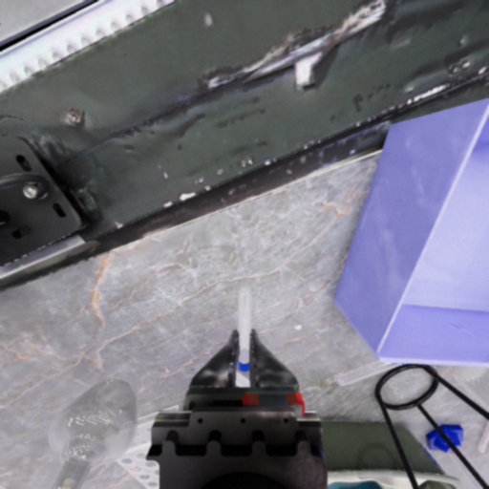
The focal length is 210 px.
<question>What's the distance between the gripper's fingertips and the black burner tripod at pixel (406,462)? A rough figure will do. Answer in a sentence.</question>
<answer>Measured at the fingertips, my distance to the black burner tripod is 8 in.</answer>
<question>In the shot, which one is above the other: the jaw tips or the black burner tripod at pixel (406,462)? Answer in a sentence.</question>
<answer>The jaw tips appear above the black burner tripod at pixel (406,462) in the shot.</answer>
